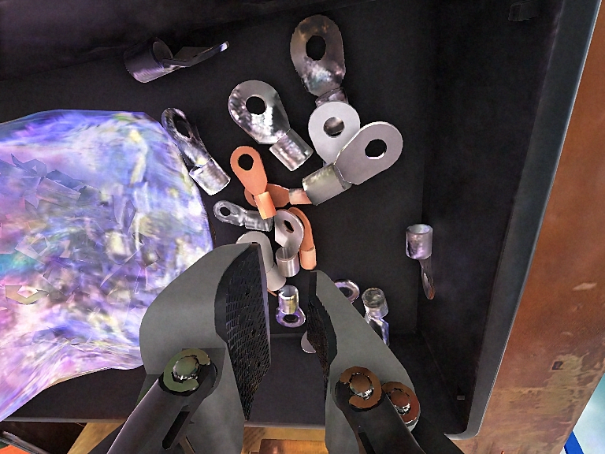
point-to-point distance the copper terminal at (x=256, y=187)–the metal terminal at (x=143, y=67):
0.068 metres
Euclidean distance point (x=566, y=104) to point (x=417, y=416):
0.085 metres
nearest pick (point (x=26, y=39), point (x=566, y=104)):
point (x=566, y=104)
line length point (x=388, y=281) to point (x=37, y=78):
0.218 metres
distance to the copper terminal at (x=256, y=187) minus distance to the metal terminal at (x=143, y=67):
0.032 metres
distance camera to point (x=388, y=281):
0.193 metres
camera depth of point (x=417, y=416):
0.066 metres
